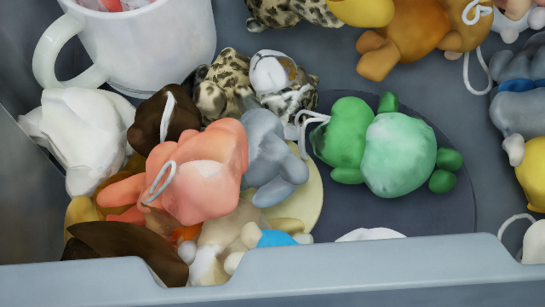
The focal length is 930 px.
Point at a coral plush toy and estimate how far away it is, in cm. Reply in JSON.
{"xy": [206, 181], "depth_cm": 42.2}
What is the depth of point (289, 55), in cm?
52.8
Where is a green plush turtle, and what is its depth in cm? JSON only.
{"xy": [398, 170], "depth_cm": 46.5}
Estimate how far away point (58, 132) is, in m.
0.461
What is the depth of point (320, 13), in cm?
50.8
